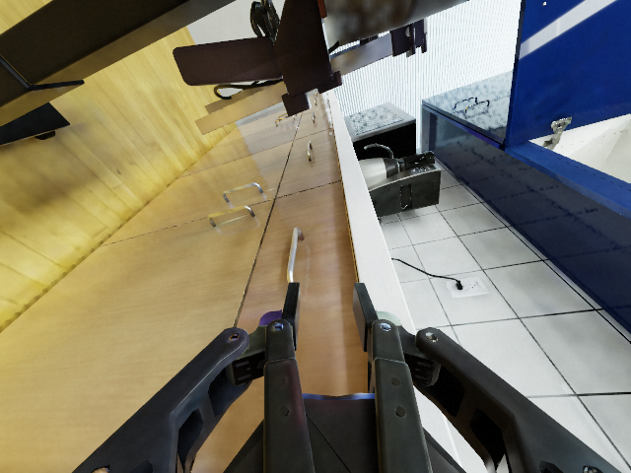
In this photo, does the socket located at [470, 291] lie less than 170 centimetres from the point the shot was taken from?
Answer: yes
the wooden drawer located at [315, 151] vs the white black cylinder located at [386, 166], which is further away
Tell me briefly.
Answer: It's the white black cylinder.
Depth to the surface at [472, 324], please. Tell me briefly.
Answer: It's 70.1 centimetres away.
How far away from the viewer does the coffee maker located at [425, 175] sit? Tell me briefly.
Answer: Maybe 91.8 centimetres.
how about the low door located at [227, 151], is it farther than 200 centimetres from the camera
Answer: no
